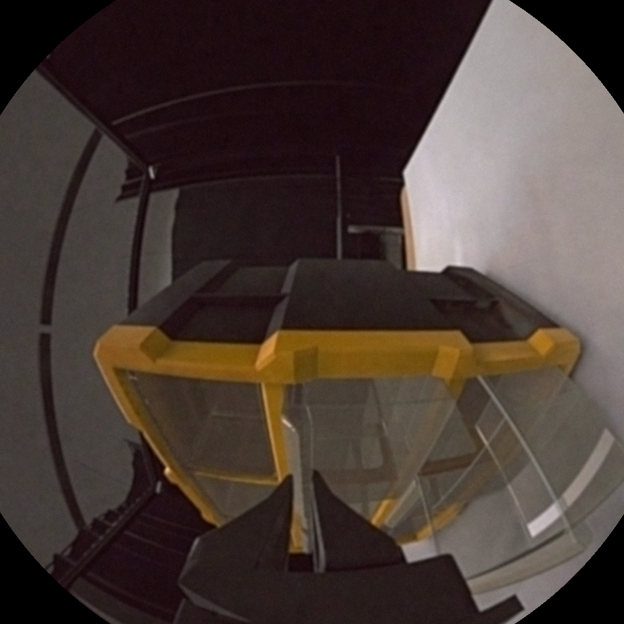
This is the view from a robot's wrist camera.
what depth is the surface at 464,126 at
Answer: 221 millimeters.
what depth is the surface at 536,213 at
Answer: 146 millimeters.
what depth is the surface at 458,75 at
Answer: 190 millimeters.
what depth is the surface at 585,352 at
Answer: 102 millimeters.
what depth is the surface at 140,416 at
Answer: 127 millimeters.
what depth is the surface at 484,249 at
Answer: 234 millimeters.
